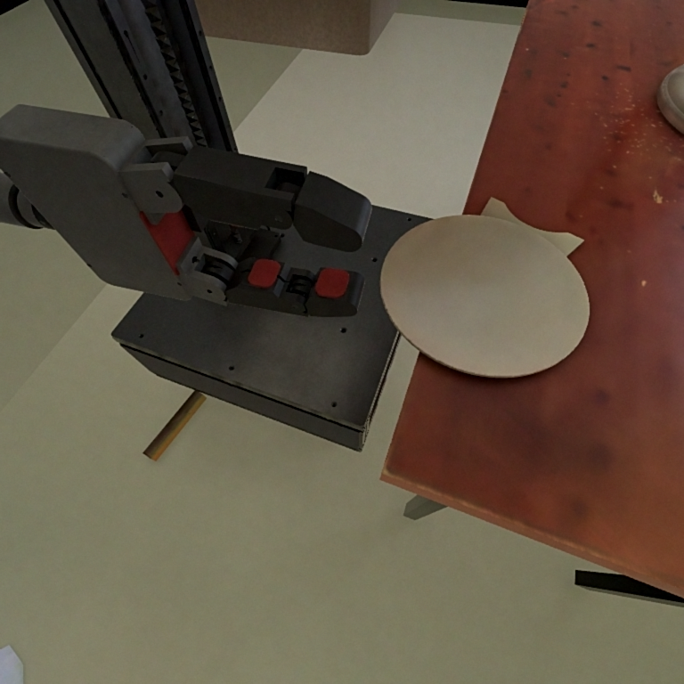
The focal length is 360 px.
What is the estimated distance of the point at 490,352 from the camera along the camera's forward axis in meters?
0.275

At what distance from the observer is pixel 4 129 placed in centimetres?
26.4

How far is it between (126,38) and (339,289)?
0.360m

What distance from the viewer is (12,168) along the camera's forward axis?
0.283m

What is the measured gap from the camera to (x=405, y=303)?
11.81 inches

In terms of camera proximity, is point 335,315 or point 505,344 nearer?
point 505,344

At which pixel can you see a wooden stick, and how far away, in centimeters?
[194,400], 101.7 centimeters

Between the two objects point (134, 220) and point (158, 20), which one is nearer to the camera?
point (134, 220)

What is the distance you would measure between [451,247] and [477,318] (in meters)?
0.080

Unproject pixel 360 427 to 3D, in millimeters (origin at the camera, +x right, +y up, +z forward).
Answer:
(30, -140, 588)

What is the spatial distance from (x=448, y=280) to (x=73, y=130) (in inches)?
12.31

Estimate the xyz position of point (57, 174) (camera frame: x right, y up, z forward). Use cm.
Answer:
(-22.0, 13.0, 27.6)

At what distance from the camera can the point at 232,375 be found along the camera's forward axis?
63.4 centimetres

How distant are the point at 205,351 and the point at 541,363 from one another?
0.561m

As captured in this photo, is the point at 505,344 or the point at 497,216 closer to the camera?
the point at 505,344

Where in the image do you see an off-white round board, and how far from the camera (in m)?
[492,315], 0.292 m

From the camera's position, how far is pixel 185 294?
0.390 meters

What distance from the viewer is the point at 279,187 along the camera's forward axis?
0.877 ft

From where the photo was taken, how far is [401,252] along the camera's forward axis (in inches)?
12.94
